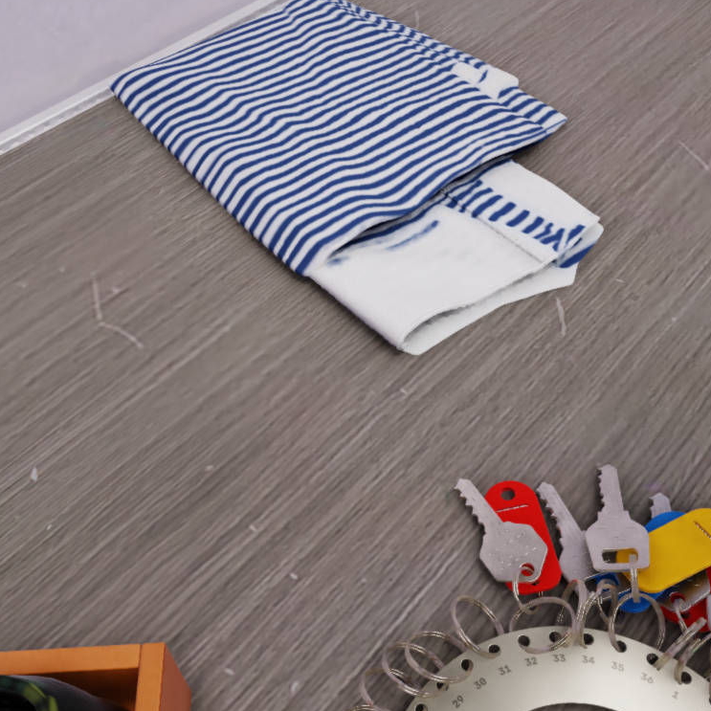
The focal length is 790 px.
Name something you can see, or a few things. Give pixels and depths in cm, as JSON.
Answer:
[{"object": "yellow plastic key tag", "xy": [674, 545], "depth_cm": 30.4}]

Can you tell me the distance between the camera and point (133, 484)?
0.337 metres

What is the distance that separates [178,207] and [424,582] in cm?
25.9

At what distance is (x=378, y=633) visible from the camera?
297 mm

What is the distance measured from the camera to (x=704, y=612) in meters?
0.296

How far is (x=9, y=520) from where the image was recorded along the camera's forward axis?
326 mm

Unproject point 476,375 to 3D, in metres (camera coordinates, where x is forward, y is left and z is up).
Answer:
(0.375, -0.057, -0.010)

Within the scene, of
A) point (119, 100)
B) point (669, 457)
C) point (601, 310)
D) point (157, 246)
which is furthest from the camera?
point (119, 100)

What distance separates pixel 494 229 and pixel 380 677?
9.46 inches

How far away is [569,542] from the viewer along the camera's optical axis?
0.314m

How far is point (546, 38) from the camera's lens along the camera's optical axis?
0.566 meters

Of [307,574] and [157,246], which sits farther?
[157,246]

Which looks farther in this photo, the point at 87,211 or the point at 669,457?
the point at 87,211

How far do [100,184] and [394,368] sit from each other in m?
0.219

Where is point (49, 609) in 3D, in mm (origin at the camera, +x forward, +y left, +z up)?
(302, 119, -99)

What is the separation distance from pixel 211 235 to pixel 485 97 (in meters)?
0.196

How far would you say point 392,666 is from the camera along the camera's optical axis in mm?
289

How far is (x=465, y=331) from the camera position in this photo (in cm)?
39.3
